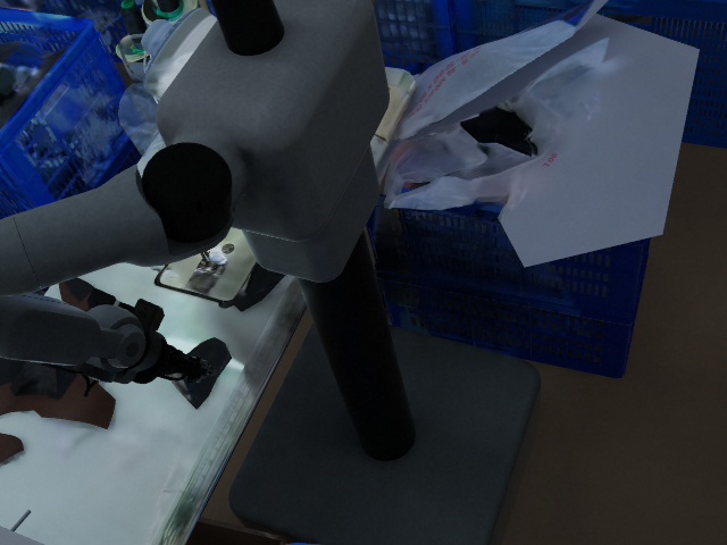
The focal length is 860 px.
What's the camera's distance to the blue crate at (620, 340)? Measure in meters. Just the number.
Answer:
2.08
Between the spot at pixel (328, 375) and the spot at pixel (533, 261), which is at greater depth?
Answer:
spot at pixel (328, 375)
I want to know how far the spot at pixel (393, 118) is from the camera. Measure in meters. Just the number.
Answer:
1.85
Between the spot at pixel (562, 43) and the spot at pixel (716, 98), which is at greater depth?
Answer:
spot at pixel (716, 98)
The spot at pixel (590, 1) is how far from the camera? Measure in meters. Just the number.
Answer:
2.02
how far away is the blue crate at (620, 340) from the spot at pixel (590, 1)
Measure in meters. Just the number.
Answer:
0.81
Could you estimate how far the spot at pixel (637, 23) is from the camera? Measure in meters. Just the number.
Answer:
2.48
